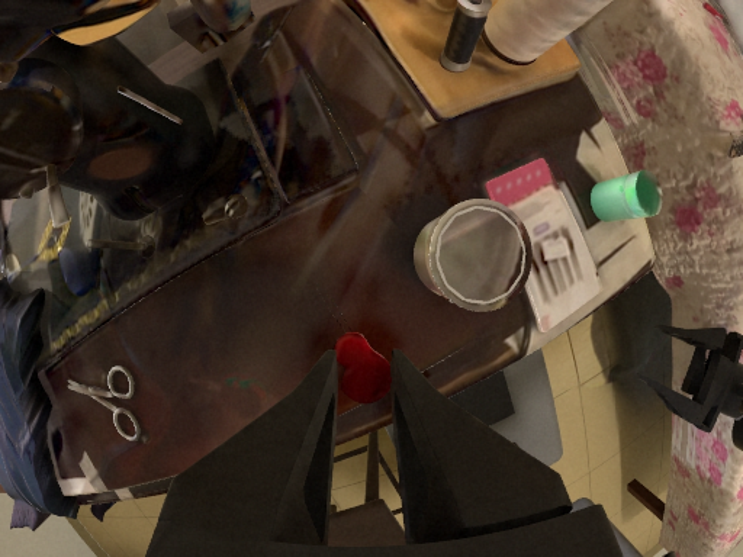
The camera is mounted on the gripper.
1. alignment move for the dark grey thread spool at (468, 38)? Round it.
Right: 0.06 metres; up: 0.13 metres.
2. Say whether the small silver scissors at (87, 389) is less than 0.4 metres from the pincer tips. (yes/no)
Yes.
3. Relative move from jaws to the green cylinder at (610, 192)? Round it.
Right: 0.16 metres; up: 0.05 metres; forward: 0.09 metres.
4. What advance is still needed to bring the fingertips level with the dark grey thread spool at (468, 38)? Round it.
0.10 metres.
